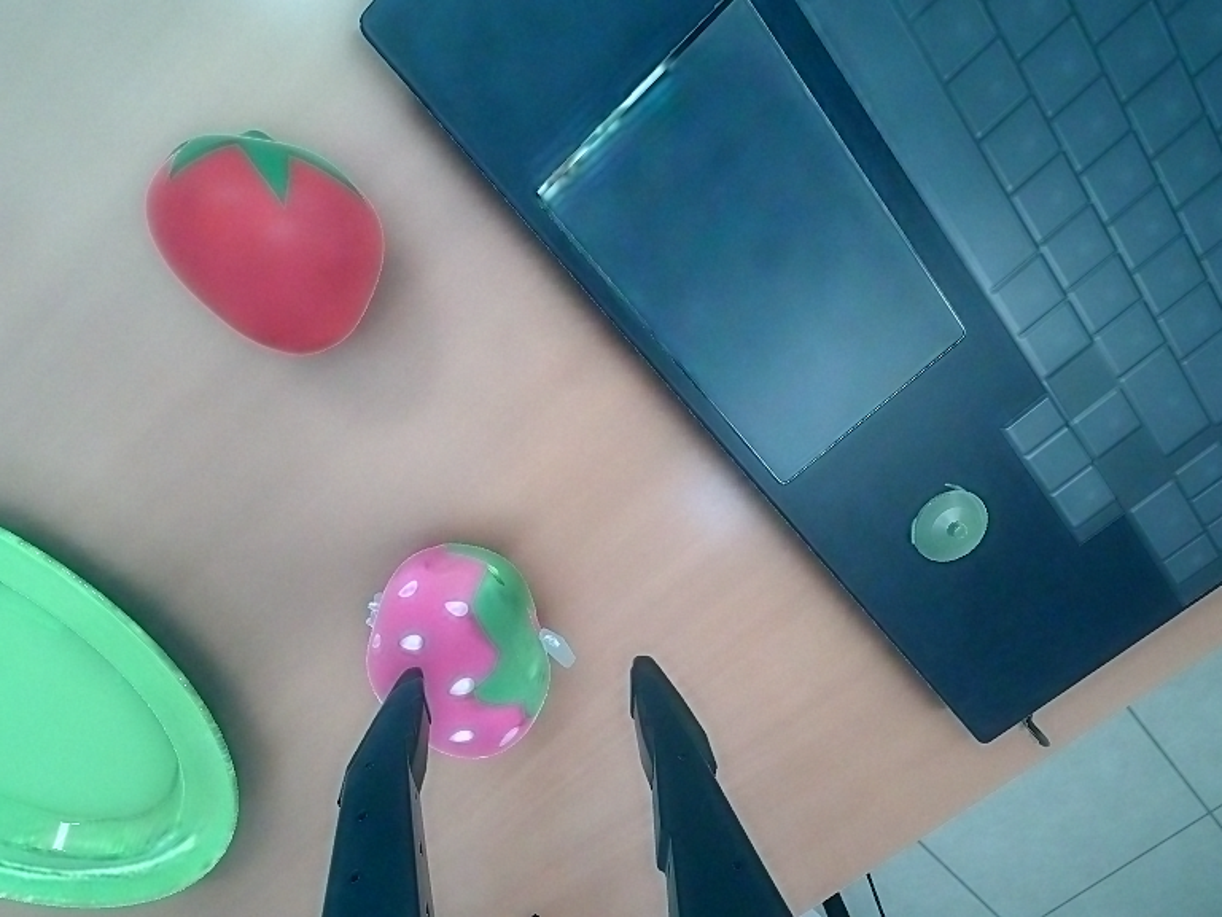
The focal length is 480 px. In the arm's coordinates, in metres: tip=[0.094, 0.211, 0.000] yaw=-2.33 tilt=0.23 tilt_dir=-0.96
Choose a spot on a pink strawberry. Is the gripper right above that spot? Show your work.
Pink strawberry: pixel (479, 677)
Spot straight below the gripper: (580, 549)
Error right in the image ~ -0.032 m
Error up in the image ~ -0.024 m
Image right, in the arm's axes = (cos(yaw), sin(yaw)) = (cos(-2.33), sin(-2.33)) = (-0.688, -0.725)
Image up, in the arm's axes = (-sin(yaw), cos(yaw)) = (0.725, -0.688)
Move = error right * image right + error up * image up = -0.032 * (-0.688, -0.725) + (-0.024) * (0.725, -0.688) = (0.005, 0.040) m
New position = tip + move = (0.094, 0.211) + (0.005, 0.040) = (0.099, 0.251) m
Distance to move = sqrt(0.005**2 + 0.040**2) = 0.040 m
Lined up (within 0.02 m)? 0.040 >= 0.02, so no
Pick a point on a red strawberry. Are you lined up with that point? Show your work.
Red strawberry: pixel (296, 241)
Spot straight below the gripper: (580, 549)
Error right in the image ~ -0.065 m
Error up in the image ~ 0.105 m
Image right, in the arm's axes = (cos(yaw), sin(yaw)) = (cos(-2.33), sin(-2.33)) = (-0.688, -0.725)
Image up, in the arm's axes = (-sin(yaw), cos(yaw)) = (0.725, -0.688)
Move = error right * image right + error up * image up = -0.065 * (-0.688, -0.725) + 0.105 * (0.725, -0.688) = (0.121, -0.025) m
New position = tip + move = (0.094, 0.211) + (0.121, -0.025) = (0.215, 0.186) m
Distance to move = sqrt(0.121**2 + (-0.025)**2) = 0.124 m
Lined up (within 0.02 m)? 0.124 >= 0.02, so no
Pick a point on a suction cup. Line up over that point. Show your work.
Suction cup: pixel (958, 524)
Spot straight below the gripper: (580, 549)
Error right in the image ~ 0.134 m
Error up in the image ~ 0.018 m
Image right, in the arm's axes = (cos(yaw), sin(yaw)) = (cos(-2.33), sin(-2.33)) = (-0.688, -0.725)
Image up, in the arm's axes = (-sin(yaw), cos(yaw)) = (0.725, -0.688)
Move = error right * image right + error up * image up = 0.134 * (-0.688, -0.725) + 0.018 * (0.725, -0.688) = (-0.079, -0.110) m
New position = tip + move = (0.094, 0.211) + (-0.079, -0.110) = (0.015, 0.101) m
Distance to move = sqrt((-0.079)**2 + (-0.110)**2) = 0.135 m
Already lined up (within 0.02 m)? 0.135 >= 0.02, so no
